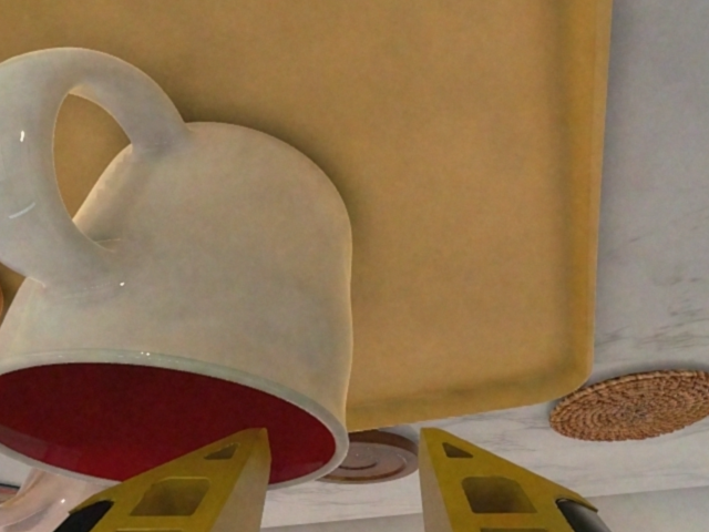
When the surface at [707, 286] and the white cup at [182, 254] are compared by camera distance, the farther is the surface at [707, 286].
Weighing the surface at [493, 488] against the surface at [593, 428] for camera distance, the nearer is the surface at [493, 488].
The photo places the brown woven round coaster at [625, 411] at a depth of 28.6 cm.
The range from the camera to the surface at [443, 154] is 13.5 cm.
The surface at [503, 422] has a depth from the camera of 31.3 cm.
